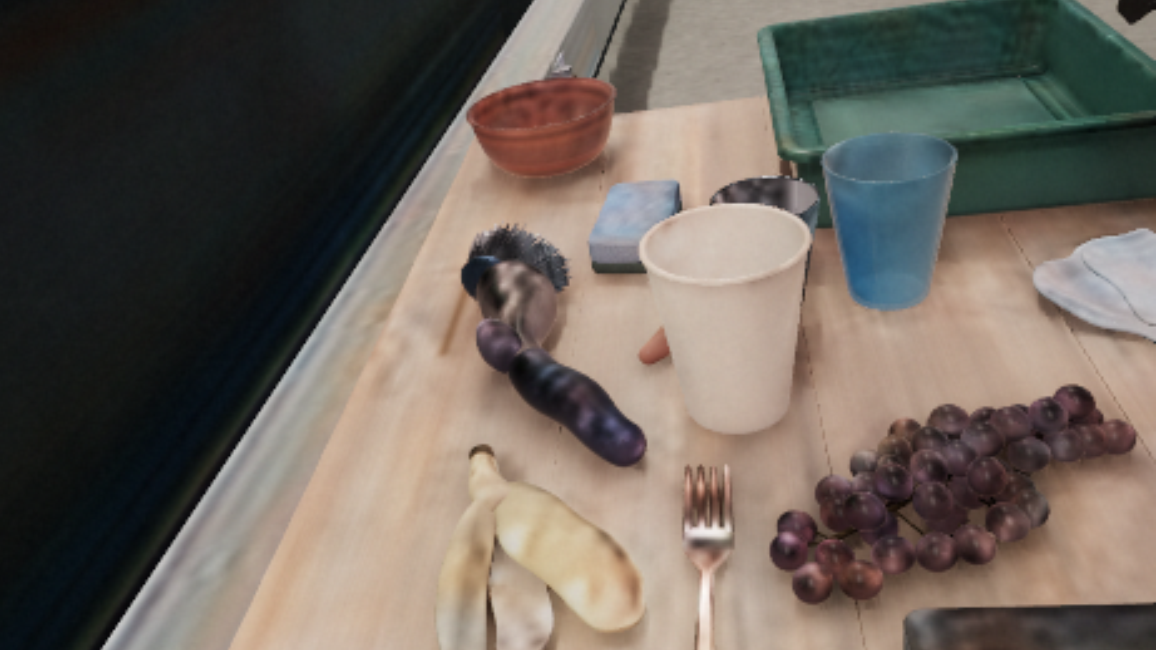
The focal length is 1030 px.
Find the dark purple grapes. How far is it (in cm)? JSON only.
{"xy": [966, 447], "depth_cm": 49.3}
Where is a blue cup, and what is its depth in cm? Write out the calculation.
Location: (903, 232)
Edges: (888, 133), (888, 310)
Apparent span = 310 - 133 = 177 px
Physical span ~ 11.5 cm
Distance = focal length * physical span / apparent span = 1030 * 11.5 / 177 = 66.9 cm
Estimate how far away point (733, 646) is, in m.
0.45
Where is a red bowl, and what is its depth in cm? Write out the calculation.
Location: (550, 116)
Edges: (472, 127), (611, 127)
Apparent span = 611 - 472 = 139 px
Physical span ~ 12.7 cm
Distance = focal length * physical span / apparent span = 1030 * 12.7 / 139 = 94.1 cm
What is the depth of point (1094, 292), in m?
0.63
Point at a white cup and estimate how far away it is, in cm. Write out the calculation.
Location: (738, 330)
Edges: (725, 203), (725, 434)
Apparent span = 434 - 203 = 231 px
Physical span ~ 13.1 cm
Distance = focal length * physical span / apparent span = 1030 * 13.1 / 231 = 58.4 cm
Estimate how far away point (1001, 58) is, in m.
0.98
